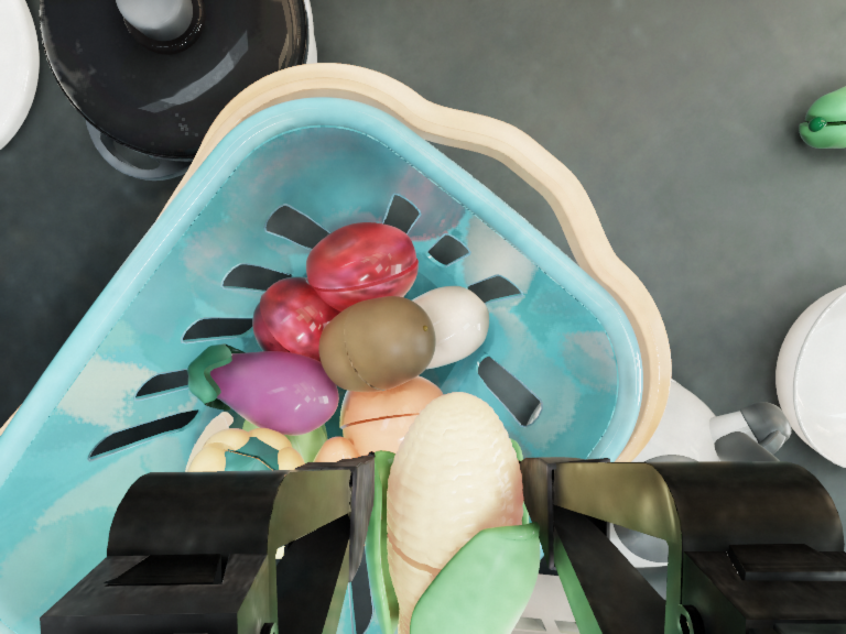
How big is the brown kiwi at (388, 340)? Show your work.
Physical span ≈ 5.8 cm
Endpoints: (321, 363), (433, 325)
Apparent span = √((433 − 321)² + (363 − 325)²) = 118 px
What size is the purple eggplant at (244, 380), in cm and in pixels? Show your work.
Physical span ≈ 7.5 cm
Endpoints: (189, 365), (336, 407)
Apparent span = √((336 − 189)² + (407 − 365)²) = 153 px
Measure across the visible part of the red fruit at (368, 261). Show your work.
Physical span ≈ 5.6 cm
Endpoints: (307, 276), (415, 251)
Apparent span = √((415 − 307)² + (276 − 251)²) = 111 px
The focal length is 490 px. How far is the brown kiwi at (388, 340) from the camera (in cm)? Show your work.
Depth = focal length × physical span / apparent span = 490 × 5.8 / 118 = 24.1 cm
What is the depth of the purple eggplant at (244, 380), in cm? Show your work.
Depth = focal length × physical span / apparent span = 490 × 7.5 / 153 = 24.0 cm
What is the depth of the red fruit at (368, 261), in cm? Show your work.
Depth = focal length × physical span / apparent span = 490 × 5.6 / 111 = 24.7 cm
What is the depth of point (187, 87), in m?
0.209
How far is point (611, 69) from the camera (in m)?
0.288
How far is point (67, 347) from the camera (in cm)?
16.1
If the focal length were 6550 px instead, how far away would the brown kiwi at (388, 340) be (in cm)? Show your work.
Depth = focal length × physical span / apparent span = 6550 × 5.8 / 118 = 321.9 cm
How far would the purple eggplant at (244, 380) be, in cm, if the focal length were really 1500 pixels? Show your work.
Depth = focal length × physical span / apparent span = 1500 × 7.5 / 153 = 73.5 cm
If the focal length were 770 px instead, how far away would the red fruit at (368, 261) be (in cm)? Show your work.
Depth = focal length × physical span / apparent span = 770 × 5.6 / 111 = 38.8 cm
